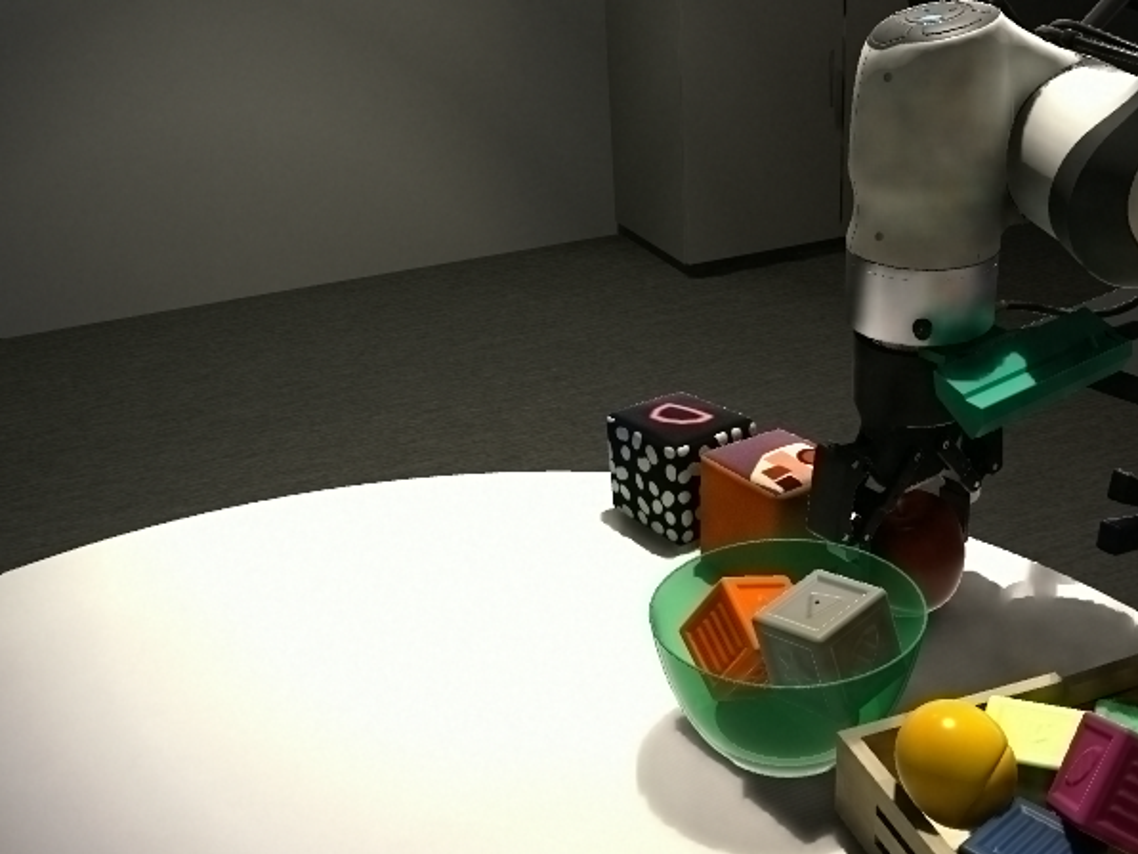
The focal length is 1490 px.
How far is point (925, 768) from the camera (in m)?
0.69
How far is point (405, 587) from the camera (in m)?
1.00
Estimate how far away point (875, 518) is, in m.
0.90
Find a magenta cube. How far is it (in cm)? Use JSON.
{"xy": [1110, 765], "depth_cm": 66.8}
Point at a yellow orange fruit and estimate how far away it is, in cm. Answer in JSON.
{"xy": [944, 744], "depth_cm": 69.0}
